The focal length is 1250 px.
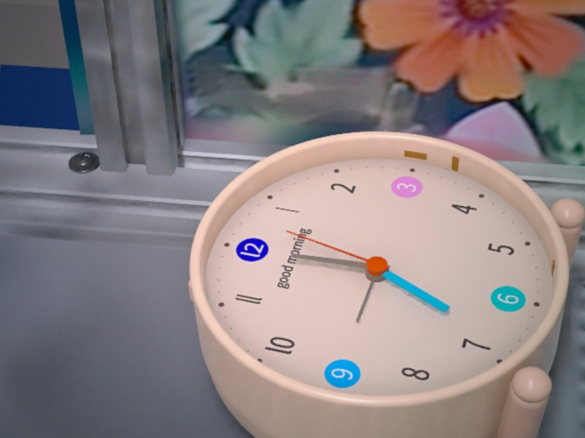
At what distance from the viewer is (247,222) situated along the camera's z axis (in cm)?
42.0

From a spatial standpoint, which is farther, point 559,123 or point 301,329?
point 559,123

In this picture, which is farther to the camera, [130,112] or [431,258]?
[130,112]

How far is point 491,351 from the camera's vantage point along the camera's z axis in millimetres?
377

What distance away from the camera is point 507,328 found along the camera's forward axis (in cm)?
38.3

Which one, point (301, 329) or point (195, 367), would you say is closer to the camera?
point (301, 329)

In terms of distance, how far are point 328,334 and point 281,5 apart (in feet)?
0.473

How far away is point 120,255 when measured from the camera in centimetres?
46.7

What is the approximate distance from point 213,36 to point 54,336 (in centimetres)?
13.1

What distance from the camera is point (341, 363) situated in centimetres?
37.5

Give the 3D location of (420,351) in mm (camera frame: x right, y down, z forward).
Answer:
(38, 40, 378)

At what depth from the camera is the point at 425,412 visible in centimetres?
35.6

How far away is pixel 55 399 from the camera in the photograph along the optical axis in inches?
16.27

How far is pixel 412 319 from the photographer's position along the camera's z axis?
1.269 feet

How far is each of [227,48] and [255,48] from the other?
0.011m

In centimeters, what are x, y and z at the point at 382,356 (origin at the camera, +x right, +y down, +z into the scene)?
(2.7, 4.1, 37.7)

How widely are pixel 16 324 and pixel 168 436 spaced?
78 millimetres
